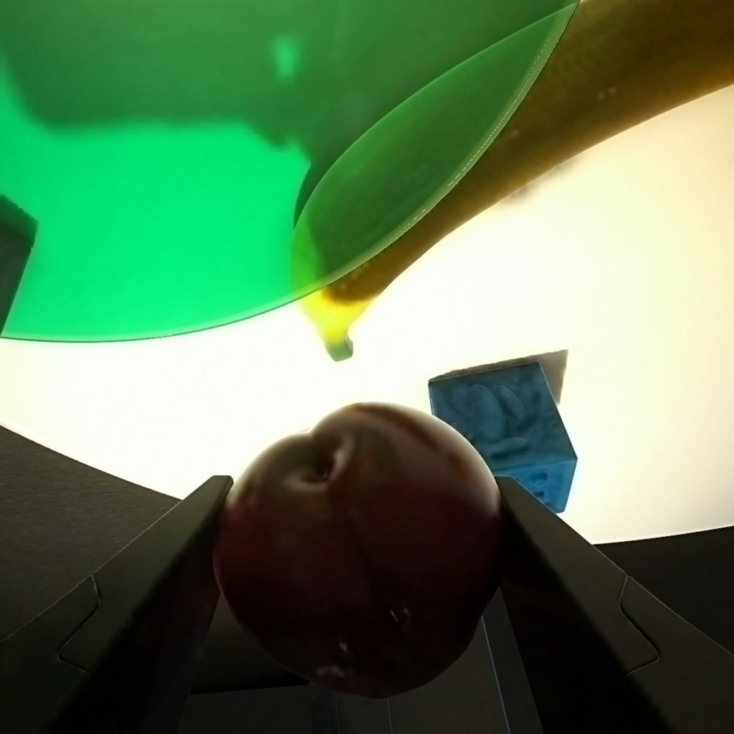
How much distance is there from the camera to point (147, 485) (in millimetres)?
324

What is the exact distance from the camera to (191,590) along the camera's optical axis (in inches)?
3.83

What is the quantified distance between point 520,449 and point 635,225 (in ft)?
0.328

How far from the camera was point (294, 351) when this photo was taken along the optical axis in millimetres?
251

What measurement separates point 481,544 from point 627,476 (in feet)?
1.119

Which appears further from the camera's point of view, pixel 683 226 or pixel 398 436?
pixel 683 226

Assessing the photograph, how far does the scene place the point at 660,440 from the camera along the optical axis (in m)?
0.358

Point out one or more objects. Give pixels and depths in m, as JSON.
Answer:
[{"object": "round dark red toy", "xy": [383, 611], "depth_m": 0.088}]

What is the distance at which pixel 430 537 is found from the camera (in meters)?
0.088

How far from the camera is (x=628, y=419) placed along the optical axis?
1.092 feet

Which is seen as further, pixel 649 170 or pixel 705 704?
pixel 649 170

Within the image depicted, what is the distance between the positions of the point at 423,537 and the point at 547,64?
11.5cm

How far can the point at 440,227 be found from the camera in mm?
164

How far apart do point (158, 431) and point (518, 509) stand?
0.222 meters

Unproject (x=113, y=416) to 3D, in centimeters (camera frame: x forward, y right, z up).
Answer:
(27.1, -11.7, -2.3)

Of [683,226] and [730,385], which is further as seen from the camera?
[730,385]

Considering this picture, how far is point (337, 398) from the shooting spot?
28.2cm

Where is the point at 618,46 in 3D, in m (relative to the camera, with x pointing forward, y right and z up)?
(0.137, 0.059, 0.075)
